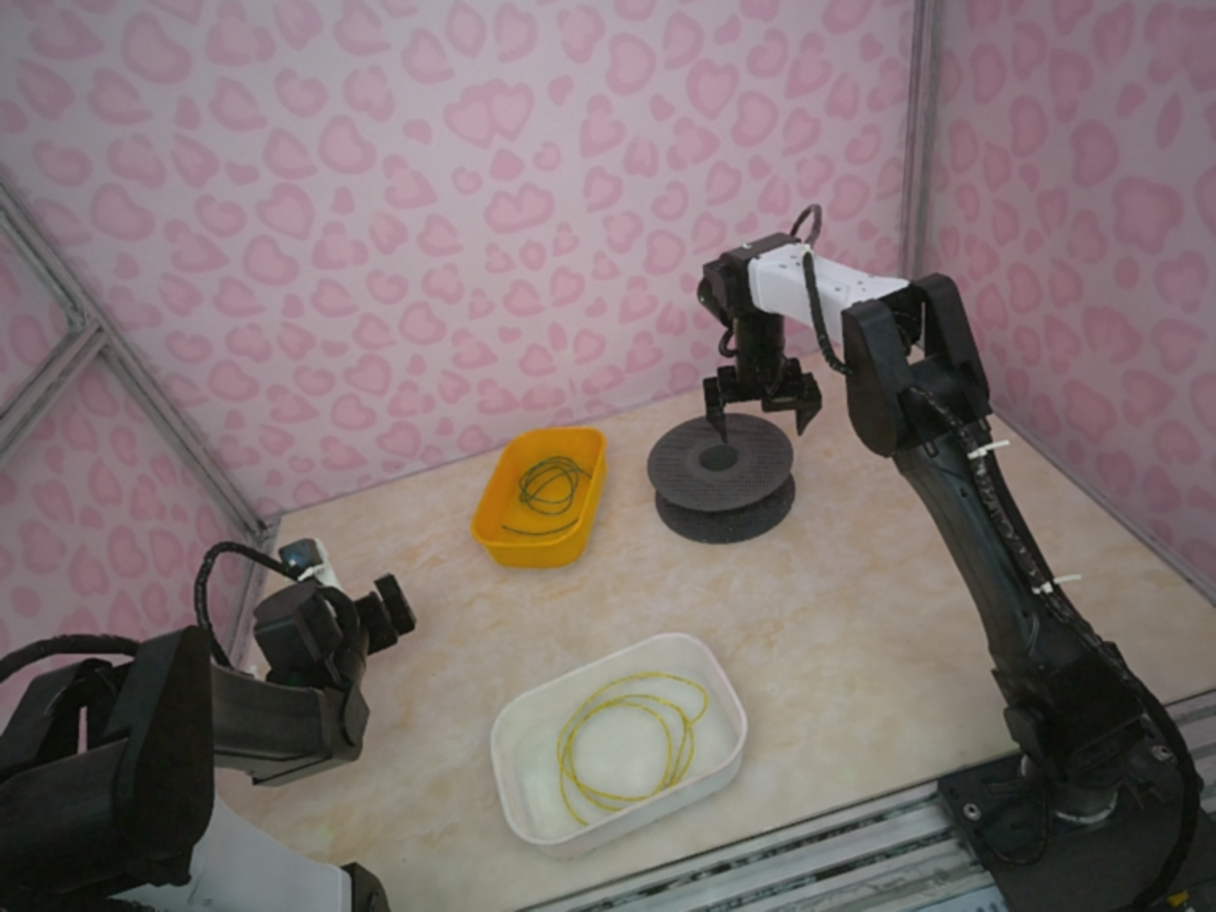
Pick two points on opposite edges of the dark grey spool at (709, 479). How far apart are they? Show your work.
True span: about 18.2 cm
Edges: (652, 484), (791, 474)
Span in pixels = sqrt((791 - 652)^2 + (484 - 474)^2) = 139 px
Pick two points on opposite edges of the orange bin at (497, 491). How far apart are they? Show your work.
True span: about 16.7 cm
Edges: (489, 480), (596, 511)
Span in pixels = sqrt((596 - 489)^2 + (511 - 480)^2) = 111 px
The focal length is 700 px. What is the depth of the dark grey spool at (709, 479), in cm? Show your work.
Depth = focal length * true span / span in pixels = 700 * 18.2 / 139 = 91.7 cm
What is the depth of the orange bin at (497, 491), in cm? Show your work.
Depth = focal length * true span / span in pixels = 700 * 16.7 / 111 = 105.3 cm
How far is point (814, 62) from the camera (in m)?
0.966
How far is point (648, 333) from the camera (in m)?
1.164
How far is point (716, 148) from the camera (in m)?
1.011
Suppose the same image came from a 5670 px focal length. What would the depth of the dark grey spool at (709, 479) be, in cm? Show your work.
Depth = focal length * true span / span in pixels = 5670 * 18.2 / 139 = 742.4 cm
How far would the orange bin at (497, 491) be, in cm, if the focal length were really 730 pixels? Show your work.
Depth = focal length * true span / span in pixels = 730 * 16.7 / 111 = 109.8 cm
